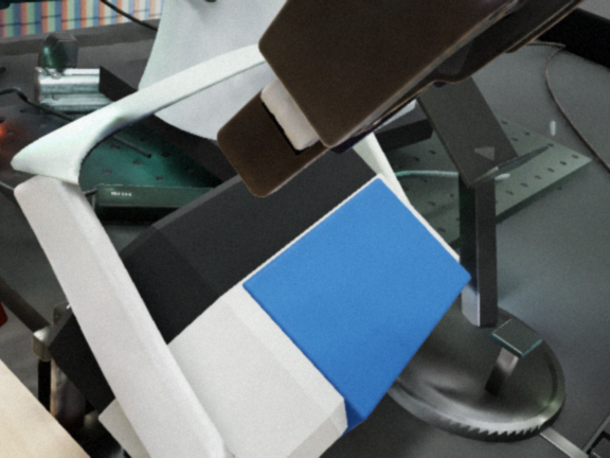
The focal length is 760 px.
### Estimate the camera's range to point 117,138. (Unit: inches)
Around 21.4 inches

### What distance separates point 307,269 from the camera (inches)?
Around 11.7 inches

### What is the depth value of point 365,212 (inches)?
Around 13.5 inches

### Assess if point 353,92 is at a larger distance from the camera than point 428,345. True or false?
False

